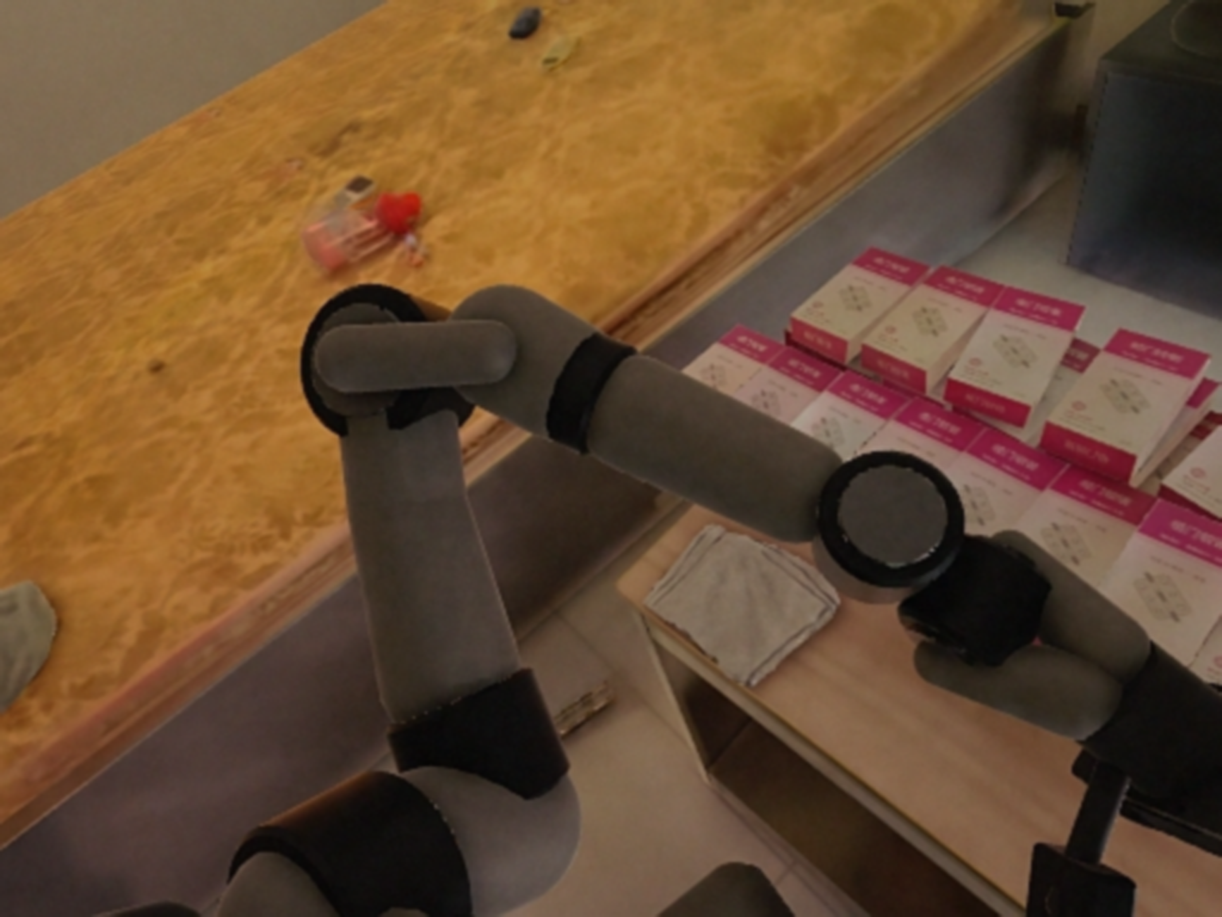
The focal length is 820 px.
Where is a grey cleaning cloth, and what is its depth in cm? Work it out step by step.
Pixel: (750, 612)
Endpoints: (701, 648), (785, 552)
Size in the image = sqrt((785 - 701)**2 + (648 - 552)**2) = 128 px
True size ~ 11.5 cm
Distance from the camera = focal length * true size / size in the image = 820 * 11.5 / 128 = 73.7 cm
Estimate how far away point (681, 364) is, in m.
1.251
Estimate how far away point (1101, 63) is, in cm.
130.6
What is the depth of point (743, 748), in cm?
107.4
